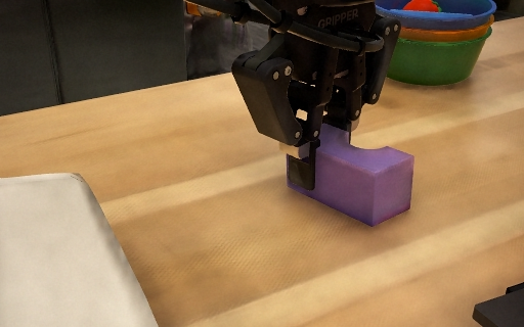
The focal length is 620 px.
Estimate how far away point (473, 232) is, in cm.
38.0
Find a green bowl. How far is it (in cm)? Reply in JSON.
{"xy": [434, 71], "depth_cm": 57.0}
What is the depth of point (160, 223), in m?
0.387
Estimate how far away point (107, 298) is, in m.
0.246
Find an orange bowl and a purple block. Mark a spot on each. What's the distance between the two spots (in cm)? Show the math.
Orange bowl: pixel (468, 35), depth ≈ 55.3 cm
Purple block: pixel (364, 187), depth ≈ 37.4 cm
Offset in the image plane ≈ 17.9 cm
Depth offset = 55.3 - 37.4 = 17.9 cm
Distance = √(offset in the image plane² + depth offset²) = √(17.9² + 17.9²) = 25.3 cm
